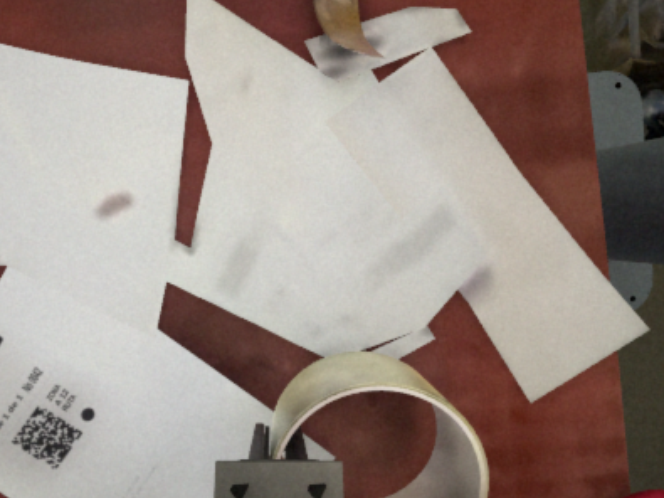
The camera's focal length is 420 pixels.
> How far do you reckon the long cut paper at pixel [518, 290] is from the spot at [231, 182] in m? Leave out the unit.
0.167
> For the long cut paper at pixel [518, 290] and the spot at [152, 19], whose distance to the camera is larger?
long cut paper at pixel [518, 290]
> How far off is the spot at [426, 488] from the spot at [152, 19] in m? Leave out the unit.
0.277
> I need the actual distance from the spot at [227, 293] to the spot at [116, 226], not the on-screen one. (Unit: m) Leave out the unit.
0.070
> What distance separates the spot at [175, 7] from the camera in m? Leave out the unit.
0.216
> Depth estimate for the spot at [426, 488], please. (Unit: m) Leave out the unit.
0.214
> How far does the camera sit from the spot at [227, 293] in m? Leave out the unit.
0.226
